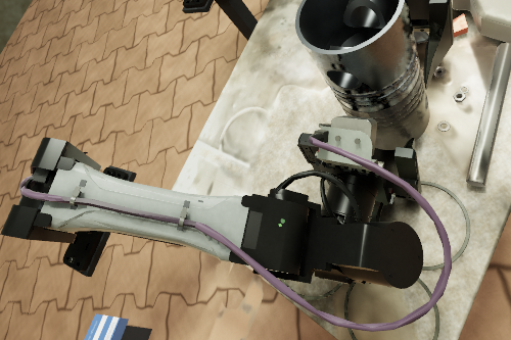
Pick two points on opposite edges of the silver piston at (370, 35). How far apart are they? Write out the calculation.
True size ~ 10.3 cm
Opposite edges: (306, 50), (412, 27)
Size in the image = sqrt((412 - 306)**2 + (50 - 27)**2) = 108 px
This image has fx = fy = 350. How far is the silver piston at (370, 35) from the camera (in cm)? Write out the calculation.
Distance = focal length * true size / size in the image = 350 * 10.3 / 108 = 33.4 cm
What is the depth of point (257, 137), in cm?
61.8
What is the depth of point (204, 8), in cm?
82.4
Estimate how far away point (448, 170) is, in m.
0.459
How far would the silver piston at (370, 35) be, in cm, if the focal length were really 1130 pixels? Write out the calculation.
Distance = focal length * true size / size in the image = 1130 * 10.3 / 108 = 107.8 cm
